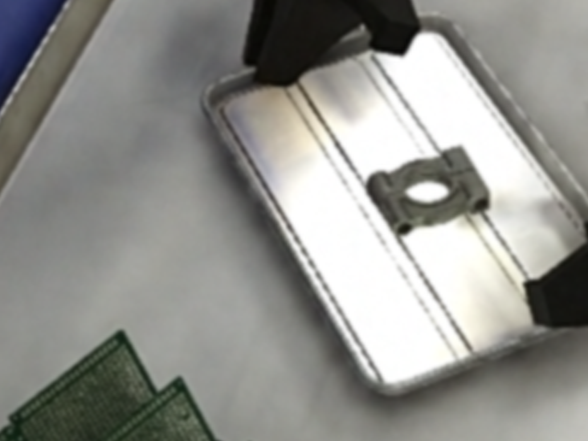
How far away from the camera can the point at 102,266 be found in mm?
1026

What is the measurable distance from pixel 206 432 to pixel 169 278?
0.590 ft

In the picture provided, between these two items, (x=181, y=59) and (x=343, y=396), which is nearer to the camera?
(x=343, y=396)

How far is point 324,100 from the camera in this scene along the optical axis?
1.075 meters

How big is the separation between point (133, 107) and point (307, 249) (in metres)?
0.160

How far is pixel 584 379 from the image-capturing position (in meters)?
0.950

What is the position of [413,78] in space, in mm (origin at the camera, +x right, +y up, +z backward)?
(63, 75, -1081)

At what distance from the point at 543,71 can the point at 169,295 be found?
0.245 m

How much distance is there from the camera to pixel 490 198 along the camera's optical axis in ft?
3.287

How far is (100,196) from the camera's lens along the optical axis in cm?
106.1

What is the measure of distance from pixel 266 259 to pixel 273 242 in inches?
0.47

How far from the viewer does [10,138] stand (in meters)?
1.072

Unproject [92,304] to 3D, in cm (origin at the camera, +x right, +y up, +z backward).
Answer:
(-9.9, -4.1, -100.8)

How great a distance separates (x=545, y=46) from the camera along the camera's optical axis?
3.654 ft

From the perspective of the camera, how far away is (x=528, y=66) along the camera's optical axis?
43.46 inches

